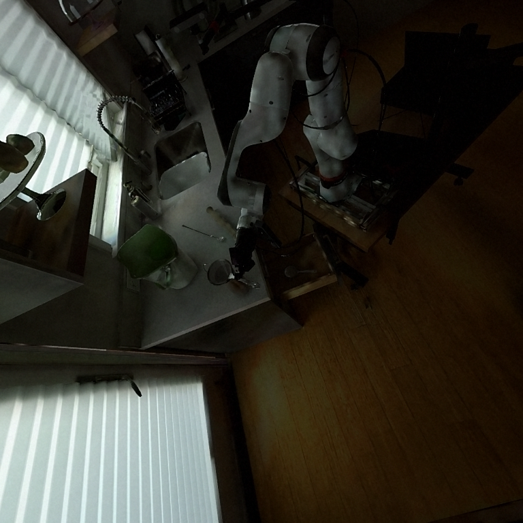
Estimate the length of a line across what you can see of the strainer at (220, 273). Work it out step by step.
Physical size ≈ 8.7 cm
Edge pixels: (215, 260), (224, 283)
Apparent size = √((224 − 215)² + (283 − 260)²) = 25 px
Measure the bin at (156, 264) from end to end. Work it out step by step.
Physical size ≈ 29.9 cm
Edge pixels: (133, 235), (178, 288)
Apparent size = √((178 − 133)² + (288 − 235)²) = 70 px
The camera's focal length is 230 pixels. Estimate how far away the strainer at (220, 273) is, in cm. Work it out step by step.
Depth = focal length × physical size / apparent size = 230 × 8.7 / 25 = 80.0 cm
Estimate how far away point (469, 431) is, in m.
1.191
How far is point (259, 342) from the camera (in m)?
1.747
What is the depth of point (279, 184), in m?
2.342
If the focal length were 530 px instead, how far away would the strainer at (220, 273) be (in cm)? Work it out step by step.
Depth = focal length × physical size / apparent size = 530 × 8.7 / 25 = 184.4 cm
